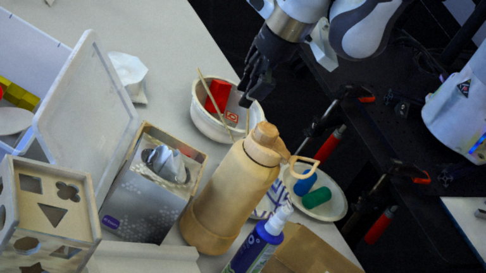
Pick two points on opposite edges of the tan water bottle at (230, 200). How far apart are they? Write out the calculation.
Actual span ≈ 8.9 cm
Endpoints: (206, 184), (250, 214)
Apparent span = √((250 - 206)² + (214 - 184)²) = 53 px
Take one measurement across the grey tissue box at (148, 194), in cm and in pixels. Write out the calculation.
Actual span ≈ 17.4 cm
Endpoints: (122, 239), (177, 148)
Apparent span = √((177 - 122)² + (239 - 148)²) = 106 px
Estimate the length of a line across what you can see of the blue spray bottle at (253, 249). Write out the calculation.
Actual span ≈ 5.0 cm
Endpoints: (243, 242), (268, 260)
Apparent span = √((268 - 243)² + (260 - 242)²) = 31 px
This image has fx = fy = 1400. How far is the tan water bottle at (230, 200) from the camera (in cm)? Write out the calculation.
Distance = focal length · actual span / apparent span = 1400 · 8.9 / 53 = 235.1 cm
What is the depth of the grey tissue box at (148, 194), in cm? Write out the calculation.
Distance = focal length · actual span / apparent span = 1400 · 17.4 / 106 = 229.8 cm
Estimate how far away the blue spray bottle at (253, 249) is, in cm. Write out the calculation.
Distance = focal length · actual span / apparent span = 1400 · 5.0 / 31 = 225.8 cm
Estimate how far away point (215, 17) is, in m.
4.479
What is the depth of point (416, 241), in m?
4.107
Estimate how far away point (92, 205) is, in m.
2.075
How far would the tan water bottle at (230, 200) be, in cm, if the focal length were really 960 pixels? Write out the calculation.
Distance = focal length · actual span / apparent span = 960 · 8.9 / 53 = 161.2 cm
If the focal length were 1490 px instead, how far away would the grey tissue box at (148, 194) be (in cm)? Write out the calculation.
Distance = focal length · actual span / apparent span = 1490 · 17.4 / 106 = 244.6 cm
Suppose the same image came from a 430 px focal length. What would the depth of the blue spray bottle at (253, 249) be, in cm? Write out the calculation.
Distance = focal length · actual span / apparent span = 430 · 5.0 / 31 = 69.4 cm
